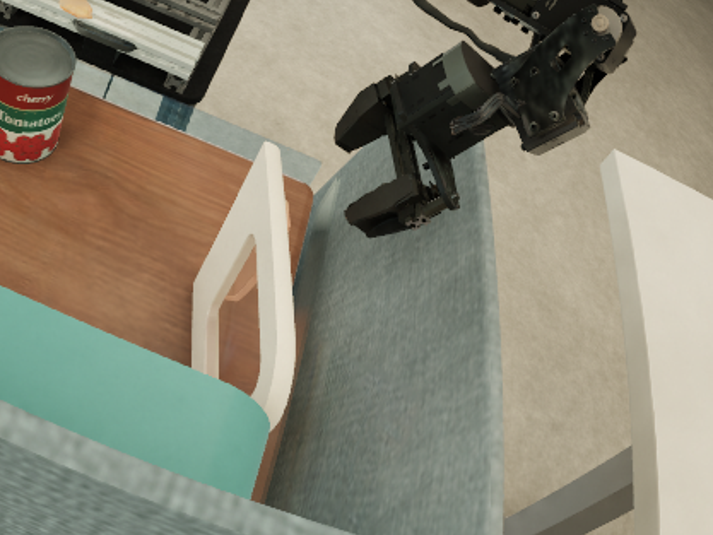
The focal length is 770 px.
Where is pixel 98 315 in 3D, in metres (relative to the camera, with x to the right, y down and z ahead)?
(-0.165, 0.034, 0.478)

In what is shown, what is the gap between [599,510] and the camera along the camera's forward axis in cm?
111.3

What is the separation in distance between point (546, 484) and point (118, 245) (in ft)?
3.768

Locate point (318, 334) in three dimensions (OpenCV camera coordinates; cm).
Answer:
(-2.7, 4.9, 57.2)

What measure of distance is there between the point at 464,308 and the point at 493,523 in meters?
0.137

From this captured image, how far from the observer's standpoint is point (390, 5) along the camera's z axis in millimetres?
2189

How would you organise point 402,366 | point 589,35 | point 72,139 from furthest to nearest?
point 72,139 → point 402,366 → point 589,35

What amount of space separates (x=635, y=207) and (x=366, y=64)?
1.341 metres

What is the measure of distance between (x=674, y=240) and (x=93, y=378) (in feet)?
1.978

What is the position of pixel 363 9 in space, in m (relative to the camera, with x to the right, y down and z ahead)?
(0.035, -0.730, 2.112)

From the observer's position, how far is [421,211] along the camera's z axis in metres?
0.394

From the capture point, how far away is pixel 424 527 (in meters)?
0.384

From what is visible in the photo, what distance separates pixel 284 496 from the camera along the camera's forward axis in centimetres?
49.1

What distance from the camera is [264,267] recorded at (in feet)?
1.250

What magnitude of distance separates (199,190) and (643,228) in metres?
0.421

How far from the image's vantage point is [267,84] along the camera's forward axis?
1.733 meters

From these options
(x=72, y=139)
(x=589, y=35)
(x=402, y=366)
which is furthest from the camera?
(x=72, y=139)

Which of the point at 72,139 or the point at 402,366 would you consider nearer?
the point at 402,366

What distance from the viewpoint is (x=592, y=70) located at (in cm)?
37.4

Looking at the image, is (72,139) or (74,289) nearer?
(74,289)

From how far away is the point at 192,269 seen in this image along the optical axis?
53.3 centimetres

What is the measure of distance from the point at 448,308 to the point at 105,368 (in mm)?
226
